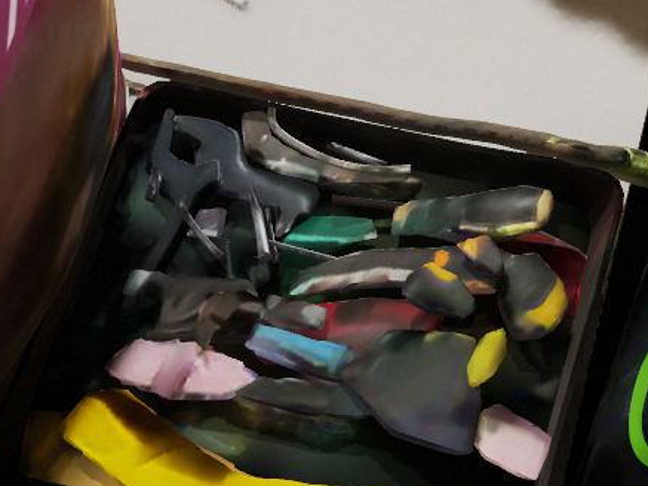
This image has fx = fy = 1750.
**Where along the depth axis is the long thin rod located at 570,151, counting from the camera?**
1.25 m or so.

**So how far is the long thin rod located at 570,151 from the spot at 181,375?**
That's roughly 0.32 m.

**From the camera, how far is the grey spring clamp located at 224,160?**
1.31 m.

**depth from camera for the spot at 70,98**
Around 1.10 m.

